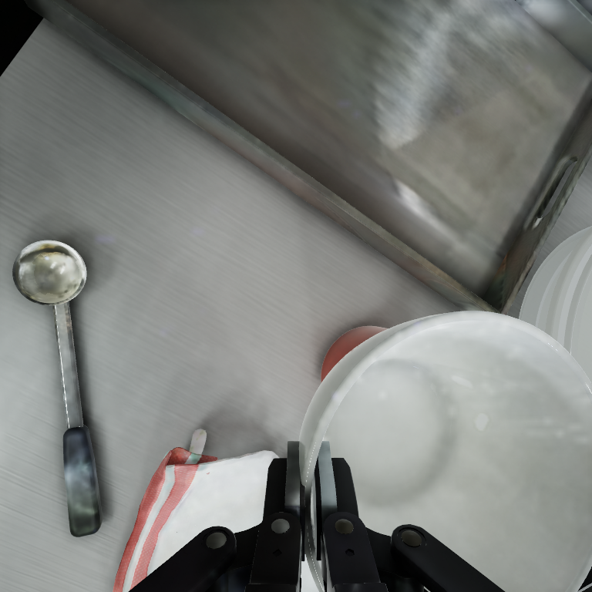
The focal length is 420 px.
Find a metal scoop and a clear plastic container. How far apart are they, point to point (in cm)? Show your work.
Metal scoop: pixel (61, 276), depth ≈ 28.9 cm
Clear plastic container: pixel (534, 306), depth ≈ 35.3 cm
Difference across the image ≈ 36.5 cm
Depth difference = 35.3 - 28.9 = 6.4 cm
Total distance = √(difference across the image² + depth difference²) = √(36.5² + 6.4²) = 37.1 cm
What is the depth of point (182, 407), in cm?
31.2
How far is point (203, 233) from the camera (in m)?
0.313
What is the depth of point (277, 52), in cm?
31.9
